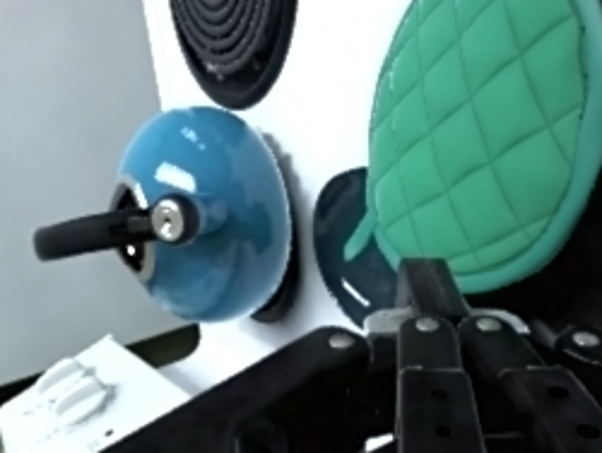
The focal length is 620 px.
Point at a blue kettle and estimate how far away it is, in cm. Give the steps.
Position in the image: (232, 256)
Edges: (120, 166), (257, 309)
Span in the image = √((257 - 120)² + (309 - 166)²) = 198 px
Physical span ≈ 17.2 cm
Depth = focal length × physical span / span in the image = 620 × 17.2 / 198 = 53.9 cm
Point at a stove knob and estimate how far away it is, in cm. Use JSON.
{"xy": [75, 408], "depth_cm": 57.2}
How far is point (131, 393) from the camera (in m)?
0.577
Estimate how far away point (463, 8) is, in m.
0.310
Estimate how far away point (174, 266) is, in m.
0.500
